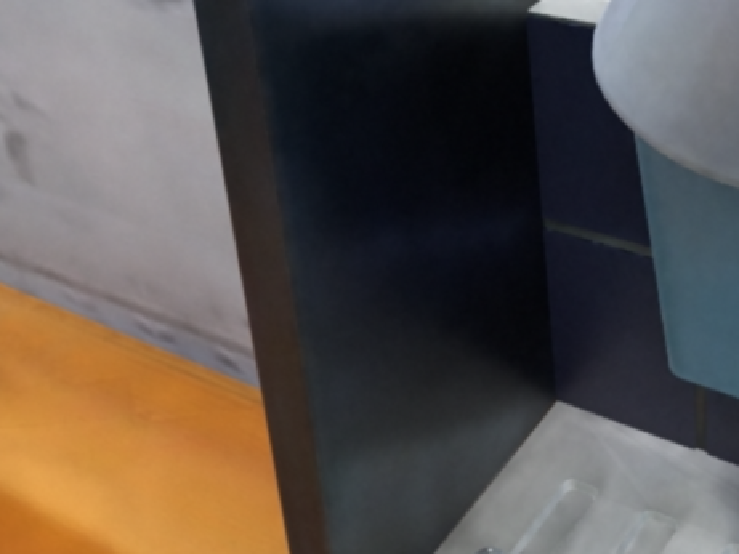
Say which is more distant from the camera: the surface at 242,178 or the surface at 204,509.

The surface at 204,509 is more distant.

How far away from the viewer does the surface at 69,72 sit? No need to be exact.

29 cm from the camera.

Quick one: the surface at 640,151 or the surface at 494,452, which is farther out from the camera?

The surface at 494,452 is farther.

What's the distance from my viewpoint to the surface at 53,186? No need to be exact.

The camera is 32 cm from the surface at 53,186.

